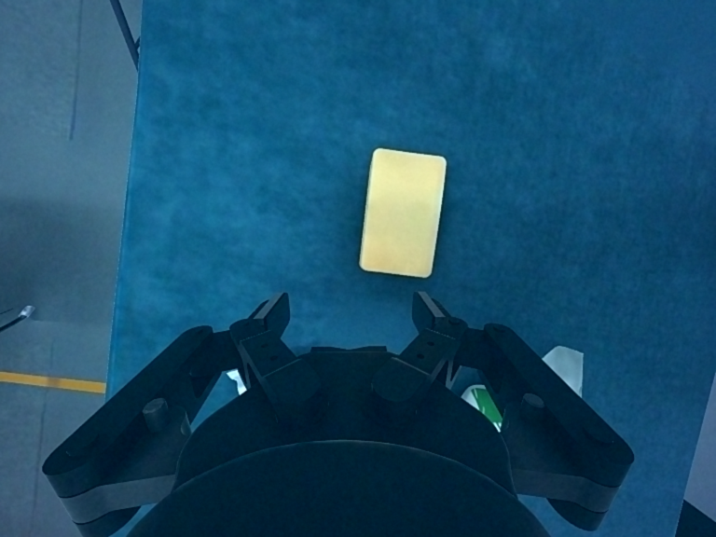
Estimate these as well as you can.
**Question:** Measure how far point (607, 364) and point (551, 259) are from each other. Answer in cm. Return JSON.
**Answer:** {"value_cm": 14.2}

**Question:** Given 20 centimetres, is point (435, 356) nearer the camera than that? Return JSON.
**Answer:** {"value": true}

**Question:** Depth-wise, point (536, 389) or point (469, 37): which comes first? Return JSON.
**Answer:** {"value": "point (536, 389)"}

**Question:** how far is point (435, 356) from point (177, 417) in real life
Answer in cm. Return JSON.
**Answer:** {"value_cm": 8.4}

